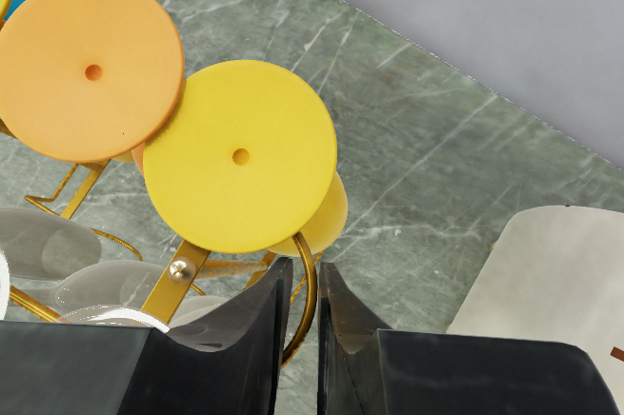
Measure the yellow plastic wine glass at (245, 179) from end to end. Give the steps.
Physical size ≈ 7.5 cm
Edges: (245, 59), (245, 253)
Apparent size = 253 - 59 = 194 px
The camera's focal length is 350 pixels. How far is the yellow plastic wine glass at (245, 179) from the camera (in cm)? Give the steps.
Distance from the camera = focal length * physical size / apparent size = 350 * 7.5 / 194 = 13.5 cm
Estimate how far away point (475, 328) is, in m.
0.334
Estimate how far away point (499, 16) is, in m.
0.423
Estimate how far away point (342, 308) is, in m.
0.093
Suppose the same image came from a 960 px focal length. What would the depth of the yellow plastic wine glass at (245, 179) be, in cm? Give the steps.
Distance from the camera = focal length * physical size / apparent size = 960 * 7.5 / 194 = 37.1 cm
